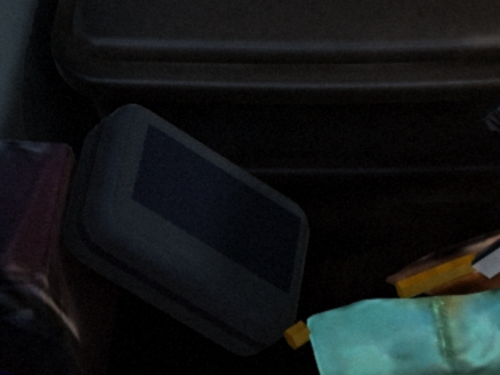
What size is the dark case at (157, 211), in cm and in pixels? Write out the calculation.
Actual span ~ 14.0 cm
Endpoints: (78, 164), (298, 296)
Apparent span = sqrt((298 - 78)**2 + (296 - 164)**2) = 257 px
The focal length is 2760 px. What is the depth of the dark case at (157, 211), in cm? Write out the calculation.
Depth = focal length * actual span / apparent span = 2760 * 14.0 / 257 = 150.4 cm
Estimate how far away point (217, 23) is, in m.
1.616
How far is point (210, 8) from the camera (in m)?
1.625
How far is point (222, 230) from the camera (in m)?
1.492
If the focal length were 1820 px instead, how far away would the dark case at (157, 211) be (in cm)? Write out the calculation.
Depth = focal length * actual span / apparent span = 1820 * 14.0 / 257 = 99.1 cm
